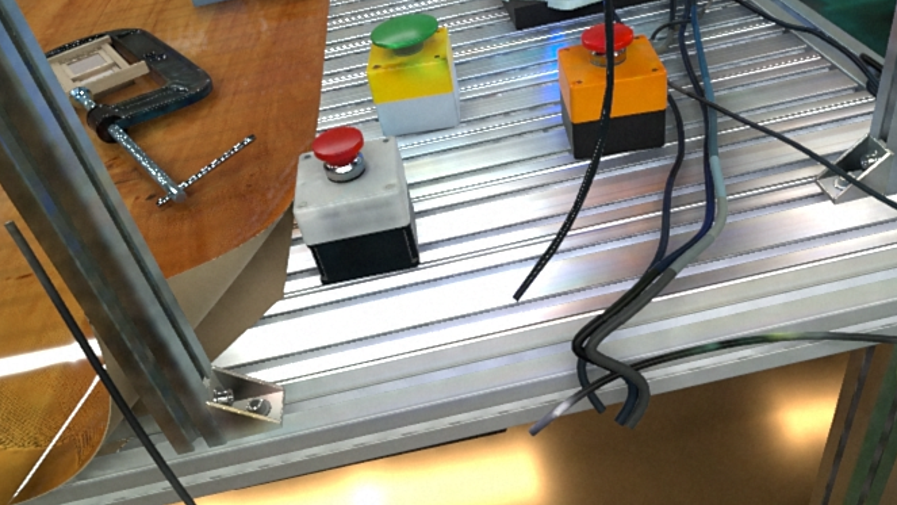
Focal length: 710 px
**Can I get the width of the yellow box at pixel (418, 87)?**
Close to 0.078 metres.

